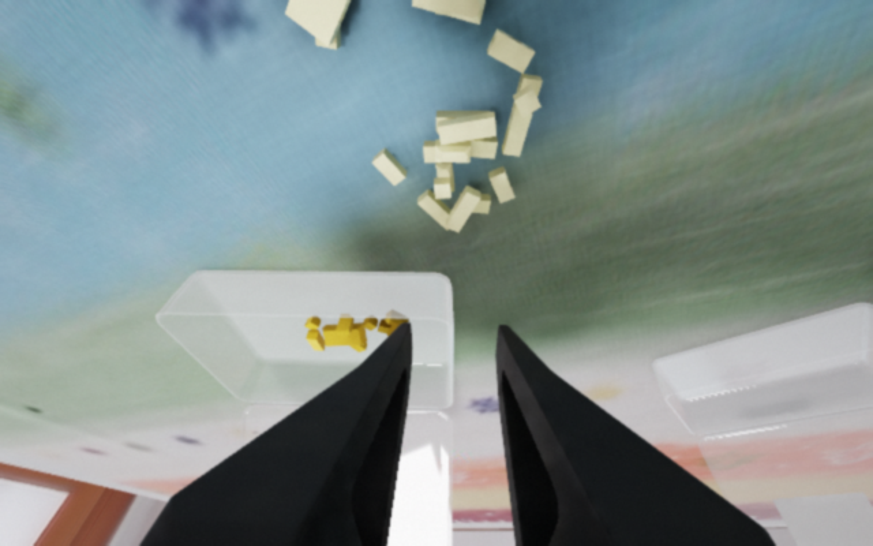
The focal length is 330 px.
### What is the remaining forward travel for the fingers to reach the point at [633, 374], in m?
0.027 metres

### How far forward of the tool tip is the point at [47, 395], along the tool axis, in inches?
1.5 inches

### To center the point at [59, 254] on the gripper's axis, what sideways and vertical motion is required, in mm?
138 millimetres left and 24 millimetres up

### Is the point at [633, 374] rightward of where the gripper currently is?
Yes

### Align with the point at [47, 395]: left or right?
Left

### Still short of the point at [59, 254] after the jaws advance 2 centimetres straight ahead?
No

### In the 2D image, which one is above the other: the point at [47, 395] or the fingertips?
The fingertips

